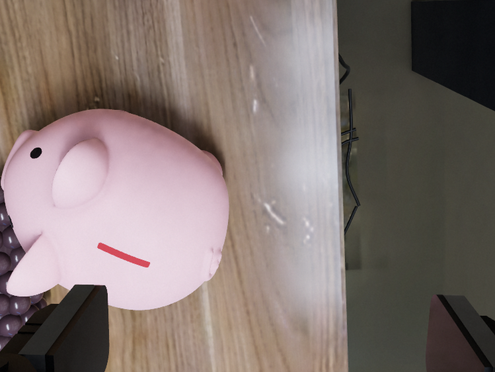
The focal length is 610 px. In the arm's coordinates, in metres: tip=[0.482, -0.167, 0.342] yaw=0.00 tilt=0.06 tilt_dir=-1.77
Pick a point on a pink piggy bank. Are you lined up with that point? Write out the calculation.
Pink piggy bank: pixel (114, 232)
Going straight down, the gripper lands at: (275, 115)
Gap right in the picture ≈ -0.089 m
Gap up in the picture ≈ -0.050 m
Picture right, in the arm's axes = (cos(yaw), sin(yaw)) = (cos(0.00), sin(0.00)) = (1.000, 0.000)
Picture up, in the arm's axes = (-sin(yaw), cos(yaw)) = (0.000, 1.000)
Move = gap right × picture right + gap up × picture up = -0.089 × (1.000, 0.000) + (-0.050) × (0.000, 1.000) = (-0.089, -0.050) m
Goal = tip + move = (0.482, -0.167) + (-0.089, -0.050) = (0.393, -0.217) m
Length of the move = √((-0.089)² + (-0.050)²) = 0.102 m
Lined up (within 0.02 m)? 0.102 ≥ 0.02, so no
